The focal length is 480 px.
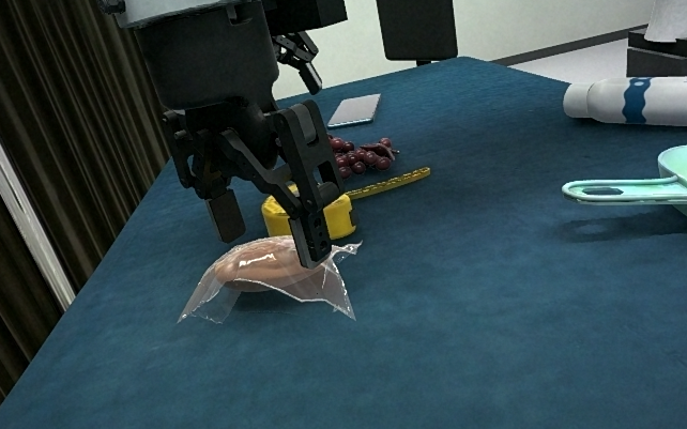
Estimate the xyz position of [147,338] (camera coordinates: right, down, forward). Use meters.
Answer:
(-0.136, 0.086, 0.333)

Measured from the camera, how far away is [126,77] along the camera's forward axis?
4.089 ft

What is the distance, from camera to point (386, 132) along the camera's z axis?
0.658 m

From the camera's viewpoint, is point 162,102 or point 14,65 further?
point 14,65

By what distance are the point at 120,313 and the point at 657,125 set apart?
1.730 ft

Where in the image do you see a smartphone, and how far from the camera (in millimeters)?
[367, 104], 793 millimeters

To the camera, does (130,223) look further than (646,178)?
Yes

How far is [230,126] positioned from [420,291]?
16.0 centimetres

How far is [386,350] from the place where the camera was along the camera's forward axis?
0.904ft

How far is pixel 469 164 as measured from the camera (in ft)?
1.627

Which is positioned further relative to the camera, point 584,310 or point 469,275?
point 469,275

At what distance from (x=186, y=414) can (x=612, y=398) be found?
21.1 centimetres

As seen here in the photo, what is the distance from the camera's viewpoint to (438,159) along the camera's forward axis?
0.525m

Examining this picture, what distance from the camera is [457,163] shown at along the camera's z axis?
50.5 cm

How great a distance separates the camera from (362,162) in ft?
1.748

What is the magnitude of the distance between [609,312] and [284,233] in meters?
0.239

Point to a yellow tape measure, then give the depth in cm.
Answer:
(342,209), 39.6 cm

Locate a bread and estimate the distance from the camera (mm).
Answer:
(284,288), 295 mm

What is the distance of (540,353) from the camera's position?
0.251 m

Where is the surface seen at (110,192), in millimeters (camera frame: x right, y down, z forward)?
(-565, -55, 1155)
